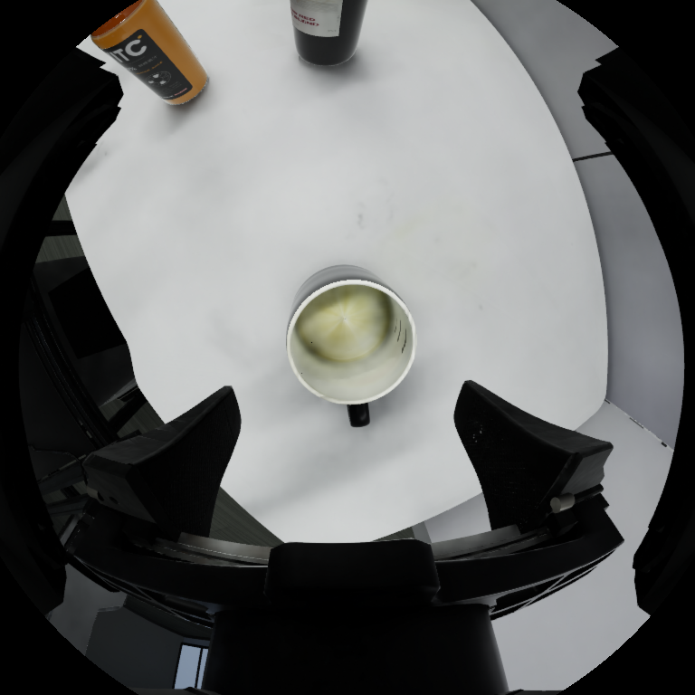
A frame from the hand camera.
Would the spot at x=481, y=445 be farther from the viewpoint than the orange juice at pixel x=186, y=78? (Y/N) N
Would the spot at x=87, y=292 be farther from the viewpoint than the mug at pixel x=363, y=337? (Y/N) Y
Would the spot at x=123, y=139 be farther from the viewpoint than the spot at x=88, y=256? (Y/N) N
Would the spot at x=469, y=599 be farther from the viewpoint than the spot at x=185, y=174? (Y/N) N
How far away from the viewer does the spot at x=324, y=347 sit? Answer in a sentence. I'd say 10.1 inches.
